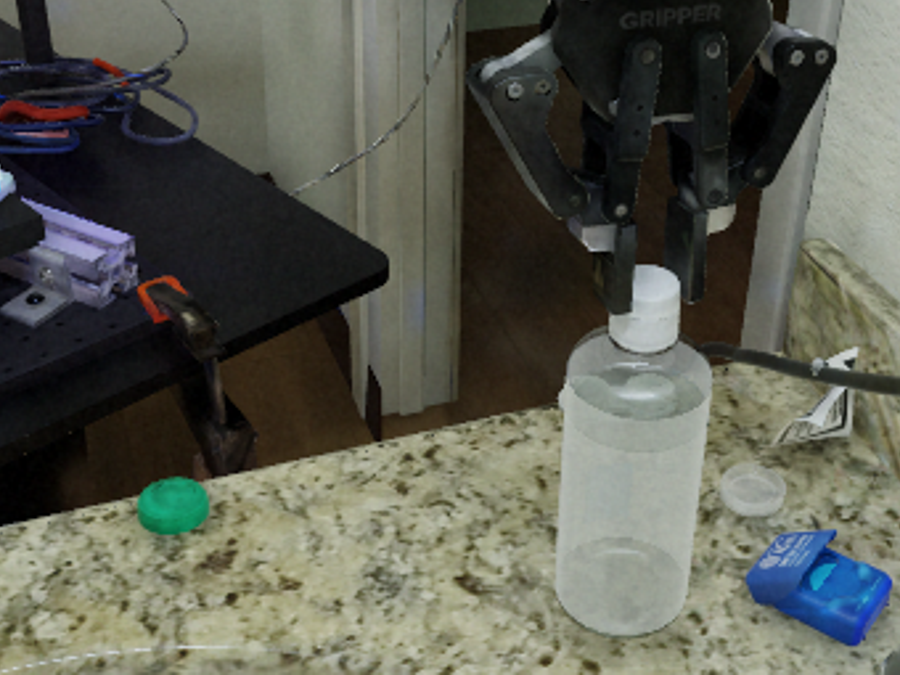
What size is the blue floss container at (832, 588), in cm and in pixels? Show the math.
Real span ≈ 5.8 cm
Edge pixels: (765, 552), (883, 607)
Span in the image = √((883 - 765)² + (607 - 552)²) = 130 px
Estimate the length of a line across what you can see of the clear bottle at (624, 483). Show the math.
Real span ≈ 5.6 cm
Edge pixels: (561, 479), (701, 489)
Span in the image = √((701 - 561)² + (489 - 479)²) = 140 px
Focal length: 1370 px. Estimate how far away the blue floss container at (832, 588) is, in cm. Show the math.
Depth = focal length · real span / span in the image = 1370 · 5.8 / 130 = 61.1 cm
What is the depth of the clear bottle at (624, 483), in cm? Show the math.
Depth = focal length · real span / span in the image = 1370 · 5.6 / 140 = 54.8 cm
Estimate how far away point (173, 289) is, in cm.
97.0
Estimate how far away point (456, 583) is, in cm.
62.1
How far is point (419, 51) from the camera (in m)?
1.761
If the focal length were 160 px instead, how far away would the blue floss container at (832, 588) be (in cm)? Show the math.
Depth = focal length · real span / span in the image = 160 · 5.8 / 130 = 7.1 cm
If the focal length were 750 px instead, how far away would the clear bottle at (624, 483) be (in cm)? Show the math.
Depth = focal length · real span / span in the image = 750 · 5.6 / 140 = 30.0 cm
